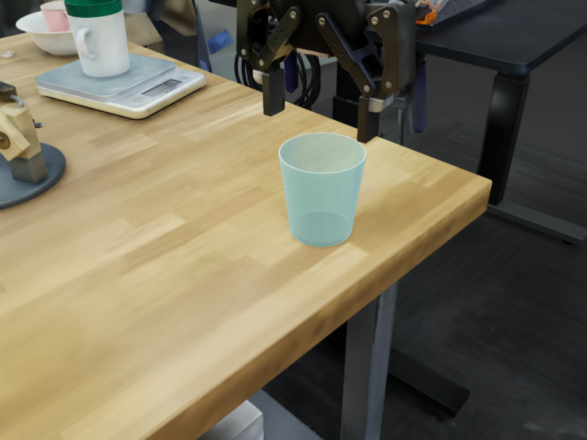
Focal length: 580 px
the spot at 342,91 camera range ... 102 centimeters
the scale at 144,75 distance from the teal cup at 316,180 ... 45 centimeters
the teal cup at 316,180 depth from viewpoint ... 47 centimeters
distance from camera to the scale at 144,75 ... 82 centimeters
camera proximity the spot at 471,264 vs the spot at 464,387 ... the spot at 464,387
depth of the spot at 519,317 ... 146 centimeters
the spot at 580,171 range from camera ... 207 centimeters
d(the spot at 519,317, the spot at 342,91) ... 81 centimeters
